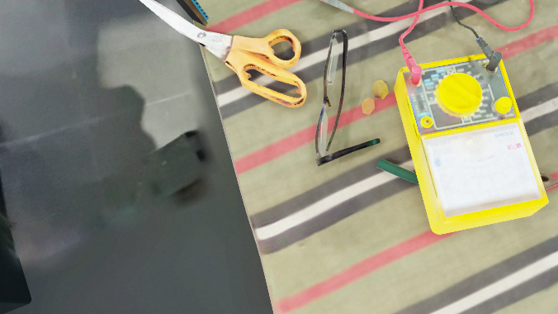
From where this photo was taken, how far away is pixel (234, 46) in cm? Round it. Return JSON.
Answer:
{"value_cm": 59}
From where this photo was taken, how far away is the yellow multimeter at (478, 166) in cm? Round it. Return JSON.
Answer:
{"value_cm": 49}
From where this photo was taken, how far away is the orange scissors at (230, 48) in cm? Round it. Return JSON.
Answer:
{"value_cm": 59}
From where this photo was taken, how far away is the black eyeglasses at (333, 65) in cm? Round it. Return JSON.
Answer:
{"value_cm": 57}
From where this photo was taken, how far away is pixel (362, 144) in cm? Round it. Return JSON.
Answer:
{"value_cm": 54}
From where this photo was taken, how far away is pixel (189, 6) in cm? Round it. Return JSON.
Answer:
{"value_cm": 49}
